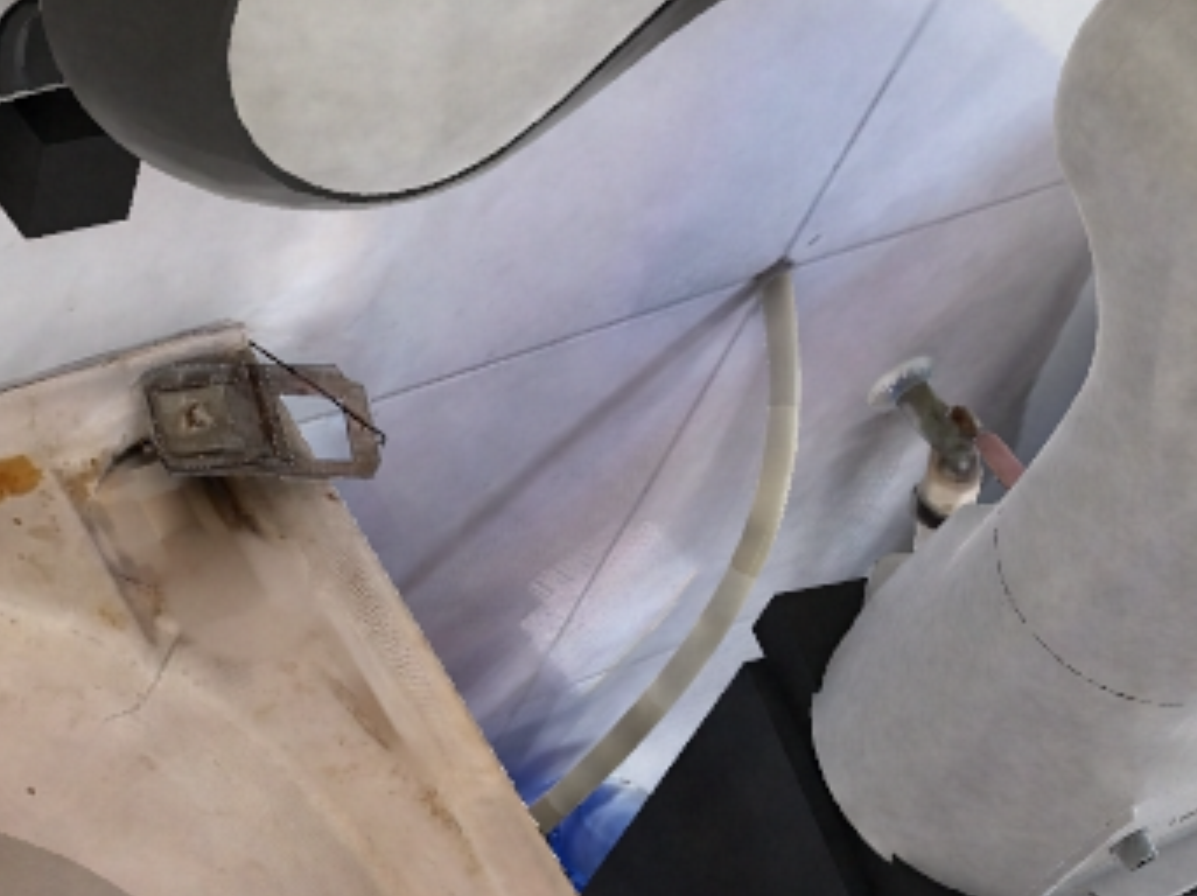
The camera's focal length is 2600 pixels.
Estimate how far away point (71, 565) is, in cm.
104.4
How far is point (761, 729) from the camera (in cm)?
110.2
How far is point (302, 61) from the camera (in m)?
0.399
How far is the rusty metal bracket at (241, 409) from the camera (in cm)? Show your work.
Real span ≈ 9.7 cm
Edge pixels: (147, 409), (371, 409)
Span in pixels = 371 − 147 = 224 px
Depth = focal length × real span / span in pixels = 2600 × 9.7 / 224 = 112.6 cm
